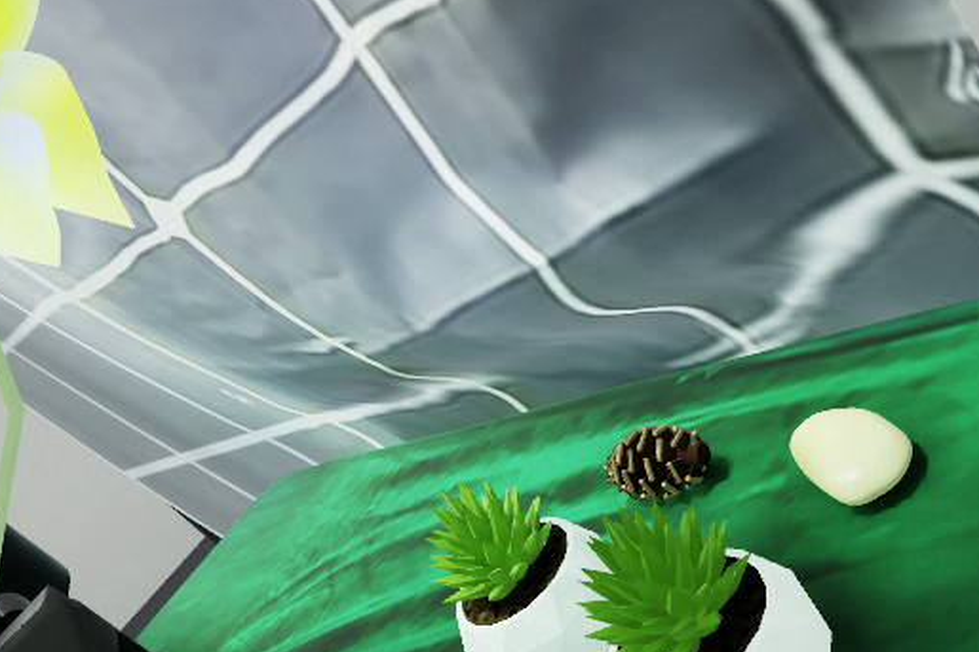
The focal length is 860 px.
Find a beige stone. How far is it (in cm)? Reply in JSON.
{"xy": [827, 449], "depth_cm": 30.2}
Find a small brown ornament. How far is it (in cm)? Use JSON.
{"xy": [652, 464], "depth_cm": 35.3}
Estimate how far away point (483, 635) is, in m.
0.298
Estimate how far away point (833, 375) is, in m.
0.363
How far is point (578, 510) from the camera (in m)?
0.405
